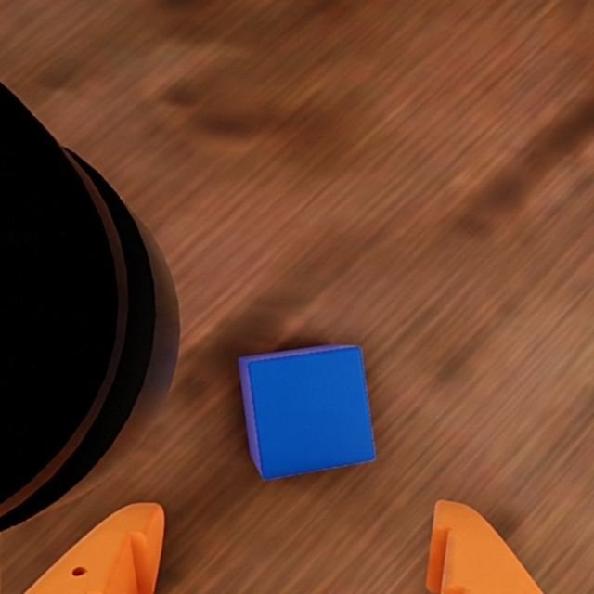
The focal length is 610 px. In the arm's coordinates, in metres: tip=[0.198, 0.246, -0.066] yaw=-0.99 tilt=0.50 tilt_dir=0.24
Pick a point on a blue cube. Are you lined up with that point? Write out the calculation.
Blue cube: at (287, 435)
Spot straight below the gripper: (253, 467)
Gap right in the picture: about 0.003 m
Gap up in the picture: about 0.009 m
Picture right, in the arm's axes = (cos(yaw), sin(yaw)) = (cos(-0.99), sin(-0.99)) = (0.549, -0.836)
Picture up, in the arm's axes = (-sin(yaw), cos(yaw)) = (0.836, 0.549)
Move = gap right * picture right + gap up * picture up = 0.003 * (0.549, -0.836) + 0.009 * (0.836, 0.549) = (0.009, 0.002) m
Target = tip + move = (0.198, 0.246) + (0.009, 0.002) = (0.207, 0.248) m
Distance to move = sqrt(0.009^2 + 0.002^2) = 0.009 m
Lined up (within 0.02 m)? 0.009 < 0.02, so yes
